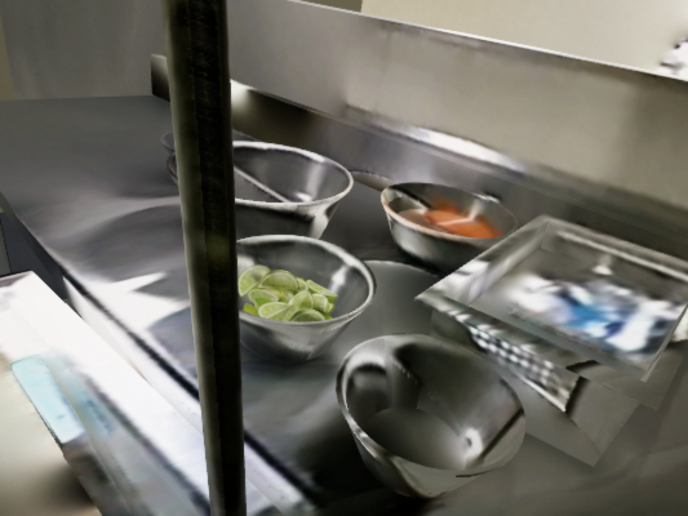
Between the small steel bowl near column 422, row 390 and the surface at column 254, row 194, the one lying at greater depth is the surface at column 254, row 194.
As the crow flies, the surface at column 625, row 333 to the small steel bowl near column 422, row 390 is 26.9 centimetres.
In this image, the depth of the surface at column 111, row 493 is roughly 38.0 centimetres.
The camera sees the surface at column 426, row 477 at a depth of 37.0 centimetres.
The surface at column 625, row 333 lies at roughly 57.1 centimetres from the camera.
The surface at column 387, row 448 has a depth from the camera of 46.0 centimetres.
